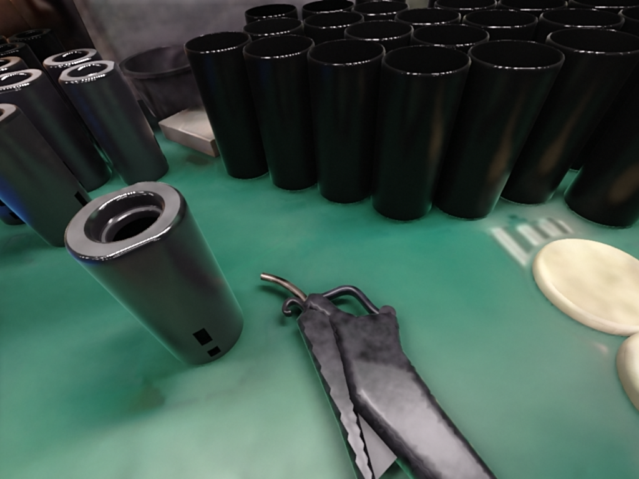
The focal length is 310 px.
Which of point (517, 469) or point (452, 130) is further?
point (452, 130)

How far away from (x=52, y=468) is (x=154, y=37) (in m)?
0.521

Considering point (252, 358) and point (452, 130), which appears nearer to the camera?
point (252, 358)

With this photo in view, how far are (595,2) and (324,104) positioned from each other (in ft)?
0.918

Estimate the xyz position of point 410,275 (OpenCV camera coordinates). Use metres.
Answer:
(0.067, 0.026, 0.225)

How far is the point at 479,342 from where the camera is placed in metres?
0.189

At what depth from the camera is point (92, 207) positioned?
5.28 inches

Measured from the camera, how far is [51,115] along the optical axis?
268 millimetres

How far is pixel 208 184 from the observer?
31.6cm

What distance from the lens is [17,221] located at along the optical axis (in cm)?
28.7

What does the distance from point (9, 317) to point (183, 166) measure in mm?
196

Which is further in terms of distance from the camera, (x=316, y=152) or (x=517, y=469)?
(x=316, y=152)

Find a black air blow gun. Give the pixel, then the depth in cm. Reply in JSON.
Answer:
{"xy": [400, 423], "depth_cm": 14.2}

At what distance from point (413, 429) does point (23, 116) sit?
313 millimetres

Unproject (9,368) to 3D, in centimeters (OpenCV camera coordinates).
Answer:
(-19.8, 8.2, 19.6)

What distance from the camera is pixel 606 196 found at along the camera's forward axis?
0.231 metres

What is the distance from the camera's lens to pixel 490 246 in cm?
23.9

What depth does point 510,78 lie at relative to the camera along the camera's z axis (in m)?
0.177
